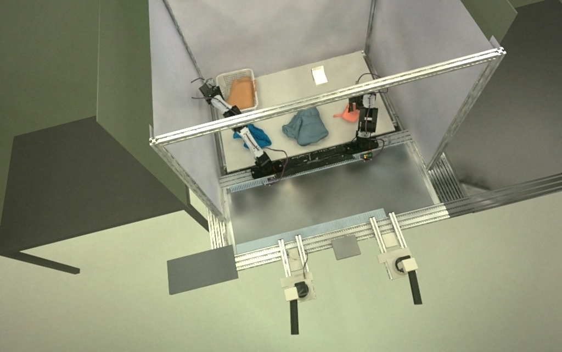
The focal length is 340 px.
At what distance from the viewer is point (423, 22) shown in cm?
166.2

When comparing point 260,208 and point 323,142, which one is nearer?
point 260,208

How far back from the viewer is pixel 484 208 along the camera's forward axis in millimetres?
1907

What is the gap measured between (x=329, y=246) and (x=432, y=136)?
2.694 ft

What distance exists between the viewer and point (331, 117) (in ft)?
7.472

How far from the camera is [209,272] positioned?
1.928 m

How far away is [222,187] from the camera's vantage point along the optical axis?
2.155 meters

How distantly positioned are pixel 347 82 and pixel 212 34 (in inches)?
37.32

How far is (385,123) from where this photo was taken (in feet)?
7.250

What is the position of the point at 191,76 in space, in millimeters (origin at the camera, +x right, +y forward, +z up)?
(-549, 2103, 609)

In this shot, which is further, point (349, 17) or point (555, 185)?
point (349, 17)

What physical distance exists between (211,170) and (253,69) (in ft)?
2.865

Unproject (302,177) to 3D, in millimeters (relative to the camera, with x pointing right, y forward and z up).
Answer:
(133, 2114, -12)

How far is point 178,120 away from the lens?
1601 mm

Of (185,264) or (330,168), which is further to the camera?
(330,168)

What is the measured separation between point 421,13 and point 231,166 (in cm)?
134.6

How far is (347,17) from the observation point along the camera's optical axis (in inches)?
88.41
